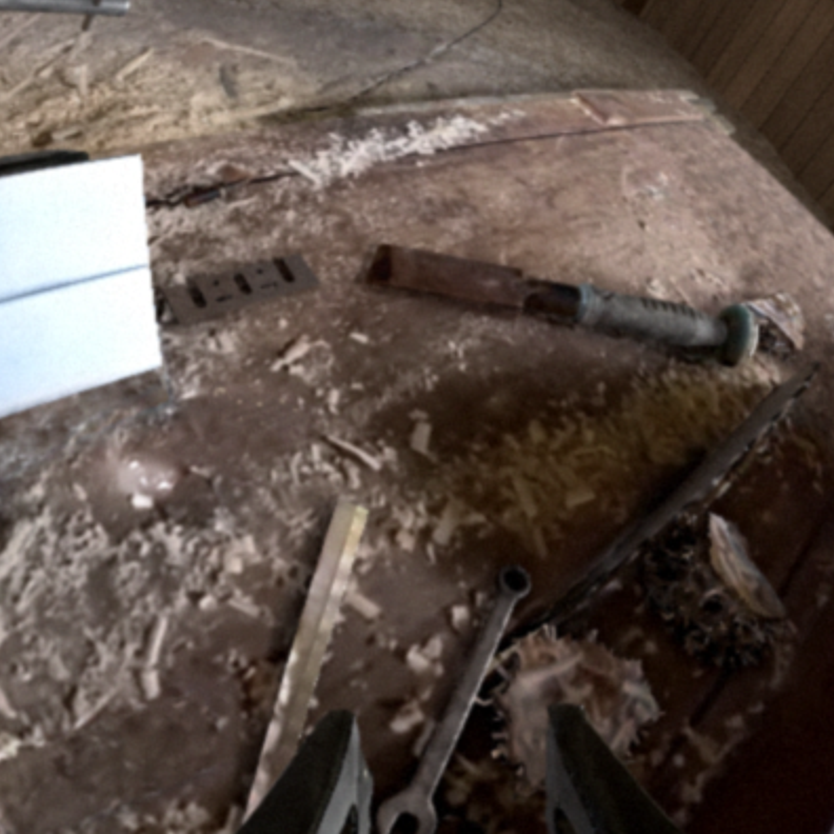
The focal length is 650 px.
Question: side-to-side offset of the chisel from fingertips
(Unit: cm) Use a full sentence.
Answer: In the left-right direction, the chisel is displaced from the claw by 8.3 centimeters right.

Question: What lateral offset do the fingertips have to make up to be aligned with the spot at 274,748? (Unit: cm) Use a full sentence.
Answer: The horizontal offset in the image from the tool tip to the spot at 274,748 is 6.3 centimeters left.

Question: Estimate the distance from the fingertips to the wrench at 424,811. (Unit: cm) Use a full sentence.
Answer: The separation between the fingertips and the wrench measures 15.5 centimeters.

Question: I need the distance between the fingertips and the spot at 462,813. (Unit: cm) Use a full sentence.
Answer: The gap from the gripper tips to the spot at 462,813 is around 16.6 centimeters.

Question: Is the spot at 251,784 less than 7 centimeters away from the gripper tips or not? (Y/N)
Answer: N.

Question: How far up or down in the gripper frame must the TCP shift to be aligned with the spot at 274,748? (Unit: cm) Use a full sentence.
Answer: In tool coordinates, the vertical delta from the gripper's pointing axis to the spot at 274,748 is 11.2 centimeters down.

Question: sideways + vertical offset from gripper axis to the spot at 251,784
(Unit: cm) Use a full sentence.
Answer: The sideways and vertical offset from the gripper's axis to the spot at 251,784 is 7.2 centimeters left and 12.1 centimeters down.

